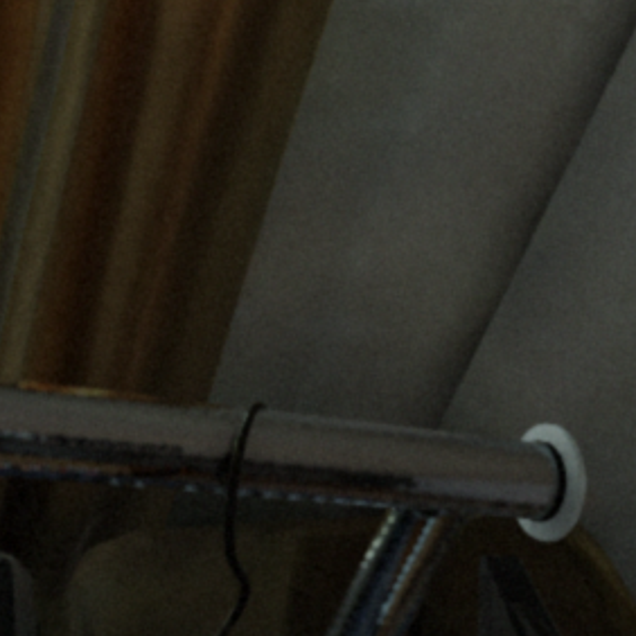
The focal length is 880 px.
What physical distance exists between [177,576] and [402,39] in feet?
2.998

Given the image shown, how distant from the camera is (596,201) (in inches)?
68.42

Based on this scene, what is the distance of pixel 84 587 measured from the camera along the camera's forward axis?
4.370 feet

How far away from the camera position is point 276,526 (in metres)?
1.603

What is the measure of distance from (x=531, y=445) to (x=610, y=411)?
4.942 ft

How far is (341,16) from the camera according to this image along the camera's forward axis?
1.278 meters

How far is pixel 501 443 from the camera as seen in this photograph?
0.283 metres

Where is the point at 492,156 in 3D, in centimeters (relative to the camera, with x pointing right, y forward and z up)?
(33.5, 165.6, 31.0)

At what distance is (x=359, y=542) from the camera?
1.627 m

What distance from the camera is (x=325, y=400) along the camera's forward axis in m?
1.824

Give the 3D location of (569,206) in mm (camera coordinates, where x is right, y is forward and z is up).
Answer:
(522, 1798, 234)

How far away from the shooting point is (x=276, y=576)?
1494 millimetres

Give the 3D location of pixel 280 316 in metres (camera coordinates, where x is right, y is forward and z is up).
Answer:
(-0.066, 1.598, 0.005)

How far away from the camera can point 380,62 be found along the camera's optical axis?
1369 millimetres

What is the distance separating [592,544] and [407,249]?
62.2 cm
